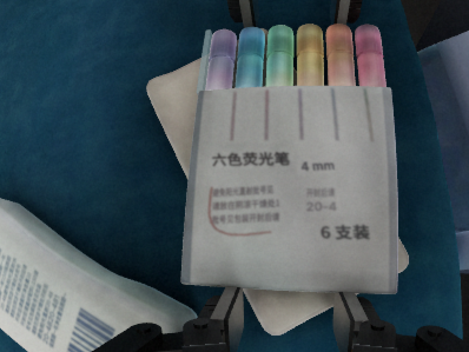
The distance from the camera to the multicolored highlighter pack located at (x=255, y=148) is 15.7 cm.
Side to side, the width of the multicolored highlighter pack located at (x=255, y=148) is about 9.3 cm.
